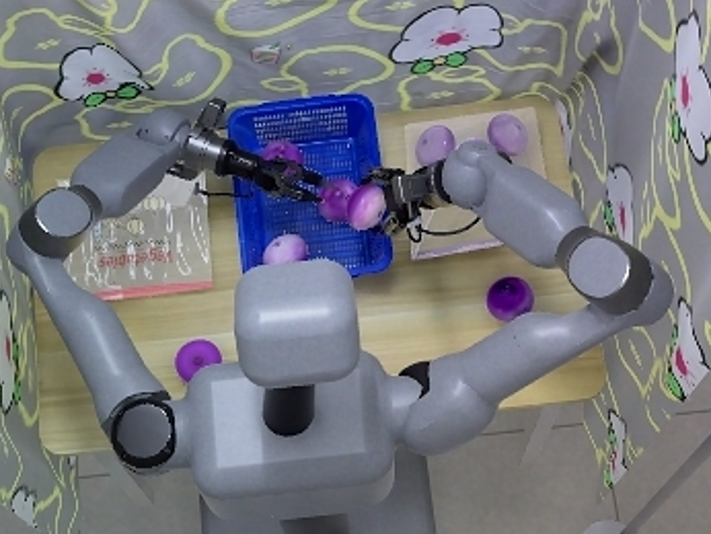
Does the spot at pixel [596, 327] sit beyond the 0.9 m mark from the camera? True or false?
True.
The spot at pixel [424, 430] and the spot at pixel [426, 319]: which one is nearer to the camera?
The spot at pixel [424, 430].
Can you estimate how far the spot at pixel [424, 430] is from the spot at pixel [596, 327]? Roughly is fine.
0.3 m.
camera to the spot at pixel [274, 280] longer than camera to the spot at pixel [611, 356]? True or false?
False.
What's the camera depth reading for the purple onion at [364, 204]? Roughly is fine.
2.2 m.
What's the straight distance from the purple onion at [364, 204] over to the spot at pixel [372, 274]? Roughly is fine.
0.2 m.
